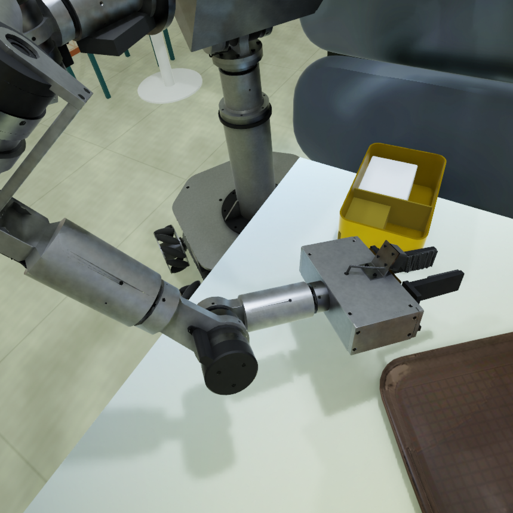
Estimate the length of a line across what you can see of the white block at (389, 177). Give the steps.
Physical size ≈ 8.5 cm
Endpoints: (365, 171), (413, 183)
Size in pixels = sqrt((413 - 365)^2 + (183 - 171)^2) = 49 px
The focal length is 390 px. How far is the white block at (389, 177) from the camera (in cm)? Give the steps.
Distance from the camera = focal length * physical size / size in pixels = 390 * 8.5 / 49 = 67.7 cm
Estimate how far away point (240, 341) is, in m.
0.367
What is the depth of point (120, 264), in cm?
32.6
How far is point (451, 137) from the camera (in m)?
0.919
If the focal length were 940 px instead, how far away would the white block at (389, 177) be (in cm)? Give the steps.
Distance from the camera = focal length * physical size / size in pixels = 940 * 8.5 / 49 = 163.1 cm
